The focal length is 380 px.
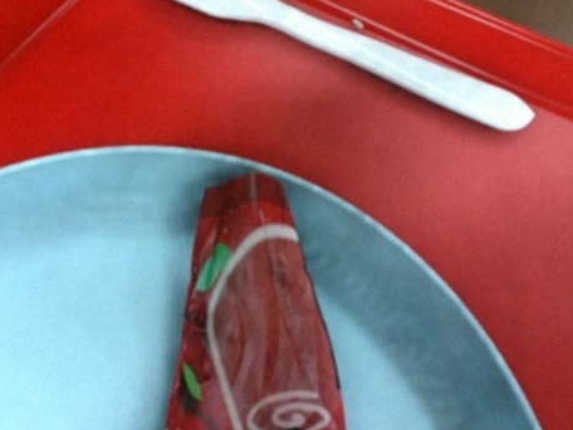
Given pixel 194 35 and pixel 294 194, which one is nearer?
pixel 294 194

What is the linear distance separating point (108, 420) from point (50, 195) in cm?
6.1

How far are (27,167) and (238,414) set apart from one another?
0.080 meters

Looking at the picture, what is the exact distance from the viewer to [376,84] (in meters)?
0.149

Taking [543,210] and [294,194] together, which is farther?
[543,210]

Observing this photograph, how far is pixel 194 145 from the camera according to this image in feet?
0.417

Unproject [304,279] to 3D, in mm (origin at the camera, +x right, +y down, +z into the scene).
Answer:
(4, 17, 98)

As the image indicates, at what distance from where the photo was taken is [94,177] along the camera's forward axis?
100 mm

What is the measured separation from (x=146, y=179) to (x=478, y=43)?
0.135 meters

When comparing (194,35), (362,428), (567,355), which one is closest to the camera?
(362,428)

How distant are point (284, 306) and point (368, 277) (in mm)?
29

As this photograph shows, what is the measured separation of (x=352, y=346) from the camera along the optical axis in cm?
10.6

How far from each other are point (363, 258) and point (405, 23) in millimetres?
104

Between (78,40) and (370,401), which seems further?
(78,40)

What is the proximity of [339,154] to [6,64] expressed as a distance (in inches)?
4.76

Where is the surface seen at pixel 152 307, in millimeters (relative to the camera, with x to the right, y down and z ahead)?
(-38, 26, 102)

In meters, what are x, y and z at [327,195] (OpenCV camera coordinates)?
(0.010, -0.005, 0.099)

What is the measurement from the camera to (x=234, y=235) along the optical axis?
88mm

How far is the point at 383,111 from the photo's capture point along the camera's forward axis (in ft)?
0.474

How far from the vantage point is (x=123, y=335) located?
98mm

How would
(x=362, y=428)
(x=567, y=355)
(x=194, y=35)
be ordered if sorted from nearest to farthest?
1. (x=362, y=428)
2. (x=567, y=355)
3. (x=194, y=35)

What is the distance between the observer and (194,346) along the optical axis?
0.289 ft

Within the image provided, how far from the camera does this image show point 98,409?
0.091 m
